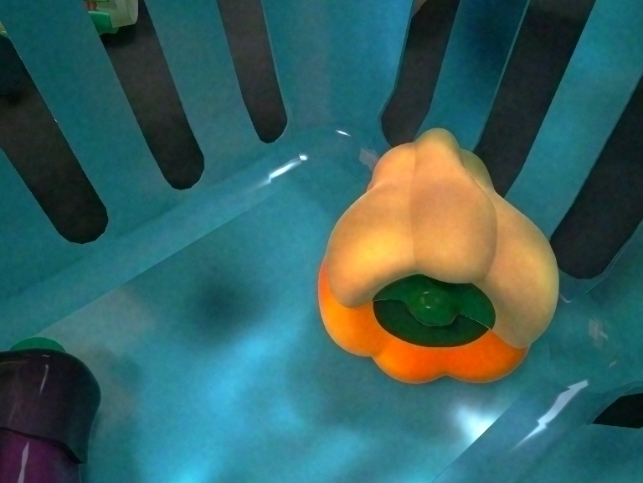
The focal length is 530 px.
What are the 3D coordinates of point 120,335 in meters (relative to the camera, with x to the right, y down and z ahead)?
(-0.053, 0.025, 0.138)

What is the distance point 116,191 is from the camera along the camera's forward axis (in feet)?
0.483

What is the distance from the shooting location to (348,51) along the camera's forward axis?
0.164 m

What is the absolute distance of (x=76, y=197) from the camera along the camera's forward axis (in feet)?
0.568

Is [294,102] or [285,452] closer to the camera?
[285,452]

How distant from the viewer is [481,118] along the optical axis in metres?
0.141

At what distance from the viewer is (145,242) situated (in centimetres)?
15.4

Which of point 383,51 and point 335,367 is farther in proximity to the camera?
point 383,51

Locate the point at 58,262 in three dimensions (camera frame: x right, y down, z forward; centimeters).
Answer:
(-7.2, 0.6, 14.5)

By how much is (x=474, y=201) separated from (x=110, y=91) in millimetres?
96

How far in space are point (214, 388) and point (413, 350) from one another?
4.9cm

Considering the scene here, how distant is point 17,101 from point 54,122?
23mm

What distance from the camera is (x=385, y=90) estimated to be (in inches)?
6.47

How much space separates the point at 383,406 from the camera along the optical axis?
12.4 cm

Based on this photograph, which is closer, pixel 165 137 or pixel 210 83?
pixel 210 83

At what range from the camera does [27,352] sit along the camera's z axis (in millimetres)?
107

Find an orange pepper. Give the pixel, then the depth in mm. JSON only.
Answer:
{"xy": [439, 238], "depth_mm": 93}

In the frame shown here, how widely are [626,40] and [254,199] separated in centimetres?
10.6
